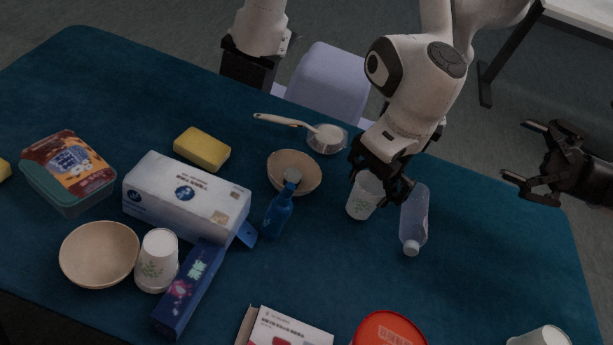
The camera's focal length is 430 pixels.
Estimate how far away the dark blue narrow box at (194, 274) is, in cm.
67.3
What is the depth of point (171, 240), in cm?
67.9
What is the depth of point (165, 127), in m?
0.98
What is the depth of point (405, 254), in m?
0.87
